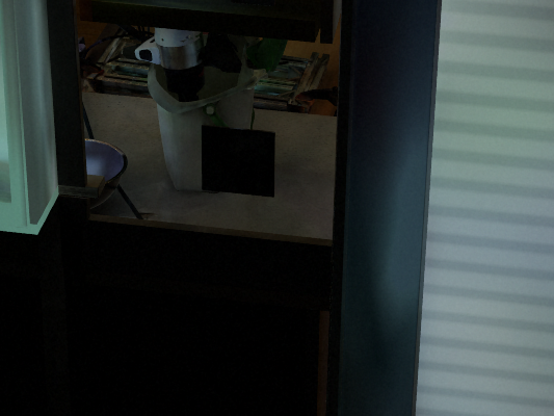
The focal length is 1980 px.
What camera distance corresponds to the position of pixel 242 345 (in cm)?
357.3

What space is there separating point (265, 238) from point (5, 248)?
47.3 cm

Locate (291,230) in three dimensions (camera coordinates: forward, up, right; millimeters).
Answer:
(3624, -41, 27)

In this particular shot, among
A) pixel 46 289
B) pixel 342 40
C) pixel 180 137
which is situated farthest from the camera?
pixel 180 137

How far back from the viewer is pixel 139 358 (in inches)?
142.89

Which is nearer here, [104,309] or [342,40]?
[342,40]

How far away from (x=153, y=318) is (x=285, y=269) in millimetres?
297

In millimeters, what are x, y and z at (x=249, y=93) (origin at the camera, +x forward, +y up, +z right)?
(3646, 212, -50)

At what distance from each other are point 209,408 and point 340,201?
65.4 centimetres

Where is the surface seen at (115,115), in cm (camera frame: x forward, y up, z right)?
(398.2, 18.5, -32.4)

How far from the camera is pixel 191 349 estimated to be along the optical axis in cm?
359.8

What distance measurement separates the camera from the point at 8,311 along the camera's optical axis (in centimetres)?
362.7

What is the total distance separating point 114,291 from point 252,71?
0.481 m

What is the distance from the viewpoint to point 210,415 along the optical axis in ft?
12.036

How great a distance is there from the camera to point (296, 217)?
366.1cm

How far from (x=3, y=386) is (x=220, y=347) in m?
0.441

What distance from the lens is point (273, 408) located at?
363.4cm

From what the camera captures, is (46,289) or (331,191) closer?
(46,289)

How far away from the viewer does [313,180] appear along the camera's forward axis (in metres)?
3.777

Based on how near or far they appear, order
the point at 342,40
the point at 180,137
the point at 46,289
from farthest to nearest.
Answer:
1. the point at 180,137
2. the point at 46,289
3. the point at 342,40

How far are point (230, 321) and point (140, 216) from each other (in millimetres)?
248

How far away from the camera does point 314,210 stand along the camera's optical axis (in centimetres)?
368.4

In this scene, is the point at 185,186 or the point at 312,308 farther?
the point at 185,186
